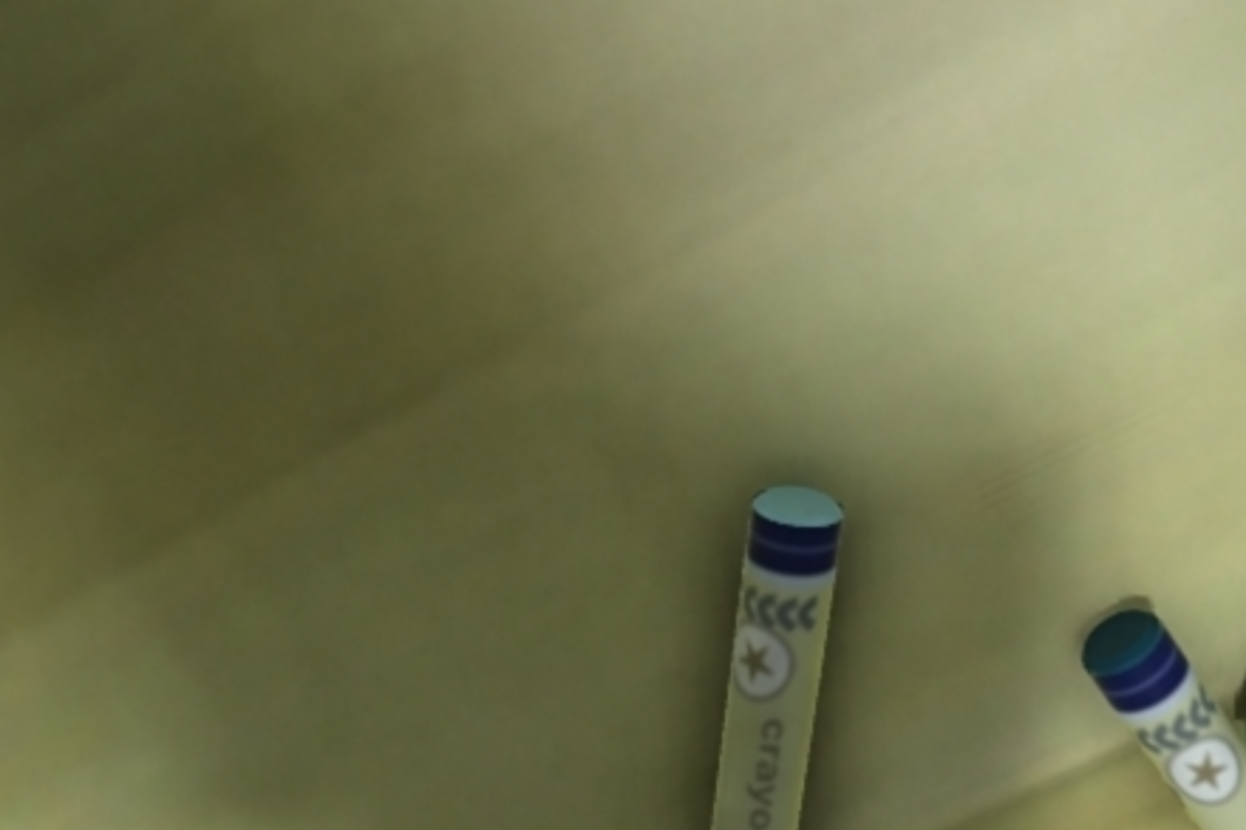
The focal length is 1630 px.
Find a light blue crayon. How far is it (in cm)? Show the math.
Pixel: (794, 582)
Edge pixels: (722, 745), (806, 757)
Span in the image = sqrt((806 - 722)^2 + (757 - 745)^2) = 85 px
True span: about 1.0 cm
Distance = focal length * true span / span in the image = 1630 * 1.0 / 85 = 19.2 cm
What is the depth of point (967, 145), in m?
0.17
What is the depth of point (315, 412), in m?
0.18
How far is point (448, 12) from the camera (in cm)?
16.2
